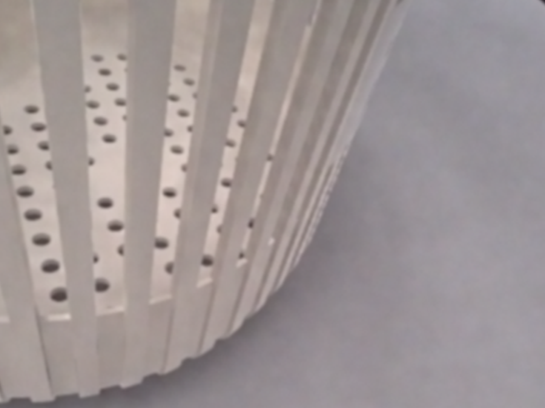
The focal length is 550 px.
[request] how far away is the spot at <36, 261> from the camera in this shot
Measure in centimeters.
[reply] around 12.3 centimeters
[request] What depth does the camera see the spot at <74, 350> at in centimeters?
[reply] around 8.5 centimeters
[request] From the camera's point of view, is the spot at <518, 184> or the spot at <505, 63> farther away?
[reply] the spot at <505, 63>
